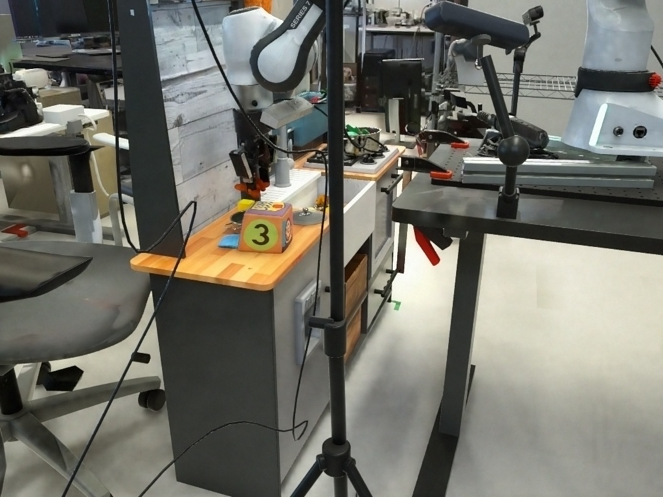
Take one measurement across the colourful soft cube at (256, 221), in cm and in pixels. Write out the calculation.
True span ~ 10.7 cm
Edges: (254, 252), (258, 201)
Span in pixels = sqrt((258 - 254)**2 + (252 - 201)**2) = 51 px
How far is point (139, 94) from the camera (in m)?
1.04
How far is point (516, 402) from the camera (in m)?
1.66
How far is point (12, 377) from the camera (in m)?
1.36
